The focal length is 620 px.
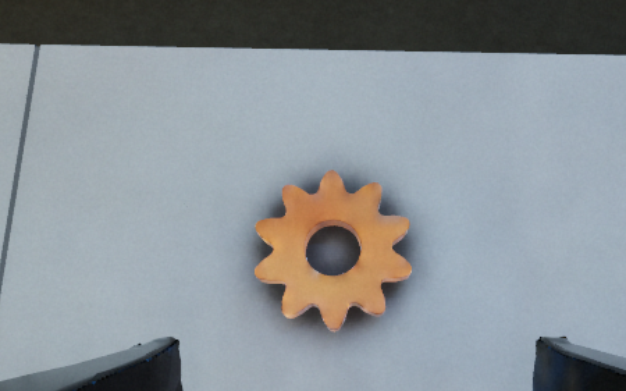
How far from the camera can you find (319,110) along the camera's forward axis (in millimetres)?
238

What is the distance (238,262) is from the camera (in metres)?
0.22

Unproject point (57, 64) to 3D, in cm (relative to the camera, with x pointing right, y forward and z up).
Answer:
(-10.0, 25.1, 5.1)

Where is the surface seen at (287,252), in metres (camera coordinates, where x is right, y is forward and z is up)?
(-0.009, 0.212, -0.020)

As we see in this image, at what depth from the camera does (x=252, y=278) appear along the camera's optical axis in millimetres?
220

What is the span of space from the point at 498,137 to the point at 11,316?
0.19m

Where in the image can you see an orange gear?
(366, 272)

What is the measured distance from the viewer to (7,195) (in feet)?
0.77

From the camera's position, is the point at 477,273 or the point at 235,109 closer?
the point at 477,273

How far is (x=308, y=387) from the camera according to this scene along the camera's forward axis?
8.18 inches

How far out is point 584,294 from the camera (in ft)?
0.69

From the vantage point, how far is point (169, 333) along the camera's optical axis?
217 millimetres

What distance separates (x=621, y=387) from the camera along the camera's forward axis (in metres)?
0.08

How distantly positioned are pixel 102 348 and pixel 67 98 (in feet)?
0.32

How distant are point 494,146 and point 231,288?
10.9 cm

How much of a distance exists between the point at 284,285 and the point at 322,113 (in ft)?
0.22

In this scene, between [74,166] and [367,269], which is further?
[74,166]
